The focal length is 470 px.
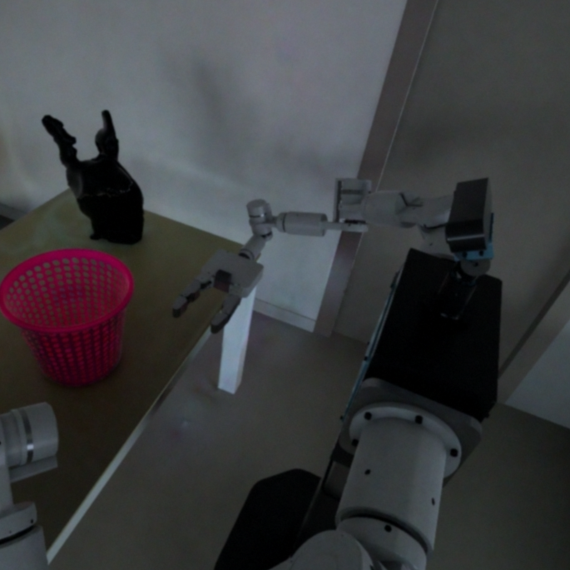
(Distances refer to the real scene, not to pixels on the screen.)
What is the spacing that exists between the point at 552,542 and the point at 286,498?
112.0cm

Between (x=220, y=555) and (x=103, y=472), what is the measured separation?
1.846ft

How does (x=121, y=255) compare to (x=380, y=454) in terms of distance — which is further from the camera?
(x=121, y=255)

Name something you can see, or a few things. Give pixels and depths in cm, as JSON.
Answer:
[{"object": "pink wastebasket", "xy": [72, 349], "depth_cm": 105.0}, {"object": "tied black bag", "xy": [117, 212], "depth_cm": 151.7}]

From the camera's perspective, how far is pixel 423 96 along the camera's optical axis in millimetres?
1681

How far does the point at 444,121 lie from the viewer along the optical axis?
1.705m

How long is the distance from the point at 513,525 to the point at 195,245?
1645 millimetres

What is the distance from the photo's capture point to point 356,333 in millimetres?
2458

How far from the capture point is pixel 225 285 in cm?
134.1

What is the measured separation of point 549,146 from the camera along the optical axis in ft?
5.352

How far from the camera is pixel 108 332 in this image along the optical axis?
1.080 m

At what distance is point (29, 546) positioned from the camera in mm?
520

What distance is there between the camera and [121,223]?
1.559m

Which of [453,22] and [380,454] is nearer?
[380,454]

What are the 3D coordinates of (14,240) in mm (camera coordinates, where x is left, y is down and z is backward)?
(879, -146, -1533)

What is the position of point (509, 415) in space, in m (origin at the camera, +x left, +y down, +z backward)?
(-1.085, 0.631, -2.260)

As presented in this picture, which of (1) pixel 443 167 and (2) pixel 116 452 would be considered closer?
(2) pixel 116 452

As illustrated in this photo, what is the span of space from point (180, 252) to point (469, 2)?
123.8cm
